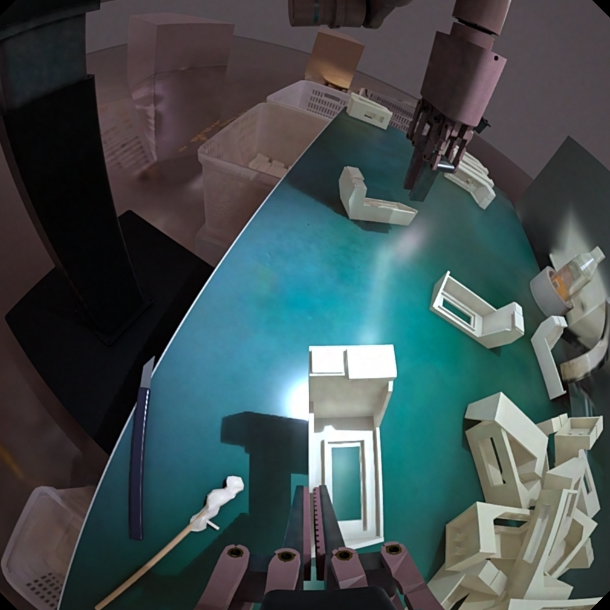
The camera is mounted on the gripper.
How far from the camera would you say the off-white plastic bracket at <550, 515> is?
Options: 2 inches | 5 inches
5 inches
From where the camera stands, is the point at <367, 545> or the point at <64, 305> closer?
Options: the point at <64, 305> | the point at <367, 545>
the point at <367, 545>
What distance is the wooden stick at <196, 523> from the camera at?
Options: 6 inches | 9 inches | 14 inches | 21 inches
6 inches
Depth check: is the point at <50, 272> in front of the point at <471, 517> from the camera's point of view?
Options: Yes | No
No
I want to know how far the point at <138, 364> is from the camera.
Options: 52 inches | 24 inches | 111 inches
24 inches
